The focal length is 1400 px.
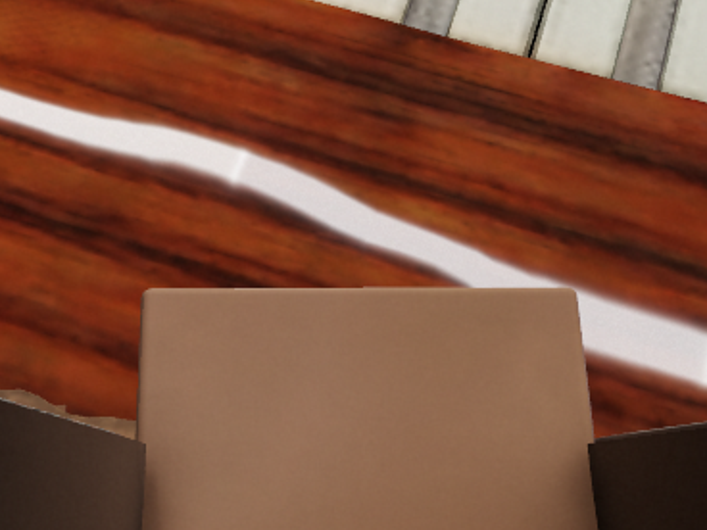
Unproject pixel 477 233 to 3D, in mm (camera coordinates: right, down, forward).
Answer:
(21, -5, 239)

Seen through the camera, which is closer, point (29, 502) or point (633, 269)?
point (29, 502)

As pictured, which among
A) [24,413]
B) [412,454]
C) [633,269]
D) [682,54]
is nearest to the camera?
[24,413]

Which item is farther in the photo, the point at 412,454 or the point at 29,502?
the point at 412,454

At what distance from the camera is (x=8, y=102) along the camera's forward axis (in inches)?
9.61

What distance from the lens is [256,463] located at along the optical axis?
88 mm

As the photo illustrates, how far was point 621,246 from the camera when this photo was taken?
0.240 m

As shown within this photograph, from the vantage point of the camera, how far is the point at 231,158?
24.2cm

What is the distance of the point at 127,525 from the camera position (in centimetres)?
7.9

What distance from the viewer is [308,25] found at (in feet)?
0.848

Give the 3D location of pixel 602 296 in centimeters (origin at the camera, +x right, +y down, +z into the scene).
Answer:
(4.1, 0.5, 23.5)

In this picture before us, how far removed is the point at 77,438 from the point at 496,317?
38mm

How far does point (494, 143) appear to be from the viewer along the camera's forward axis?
0.249 meters

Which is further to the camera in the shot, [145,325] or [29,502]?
[145,325]

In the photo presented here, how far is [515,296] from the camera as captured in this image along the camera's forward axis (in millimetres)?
94

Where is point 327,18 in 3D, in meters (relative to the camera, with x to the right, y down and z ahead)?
(-0.005, -0.046, 0.260)

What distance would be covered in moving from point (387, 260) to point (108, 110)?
2.22 inches

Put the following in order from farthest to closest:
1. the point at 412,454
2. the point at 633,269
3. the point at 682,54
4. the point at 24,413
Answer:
the point at 682,54 → the point at 633,269 → the point at 412,454 → the point at 24,413

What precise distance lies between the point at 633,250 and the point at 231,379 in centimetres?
16.0

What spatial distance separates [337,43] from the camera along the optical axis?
0.843 feet

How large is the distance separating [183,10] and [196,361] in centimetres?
17.7

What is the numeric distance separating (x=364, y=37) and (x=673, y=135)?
58 mm
